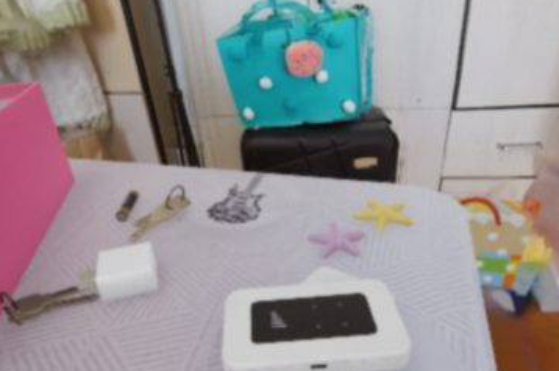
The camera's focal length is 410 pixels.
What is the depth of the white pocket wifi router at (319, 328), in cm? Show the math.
Actual size ~ 9.4 cm
Edge pixels: (223, 337), (402, 322)
Apparent size = sqrt((402 - 223)**2 + (337 - 322)**2) = 180 px
Distance from the camera = focal length * actual size / apparent size = 410 * 9.4 / 180 = 21.4 cm
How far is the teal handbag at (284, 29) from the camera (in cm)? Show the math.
Actual size ~ 29.6 cm
Edge pixels: (220, 35), (365, 23)
Apparent size = sqrt((365 - 220)**2 + (35 - 23)**2) = 145 px
Distance from the camera = focal length * actual size / apparent size = 410 * 29.6 / 145 = 83.7 cm
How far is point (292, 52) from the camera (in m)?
0.817
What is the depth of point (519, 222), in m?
0.982
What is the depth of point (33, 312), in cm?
27.6
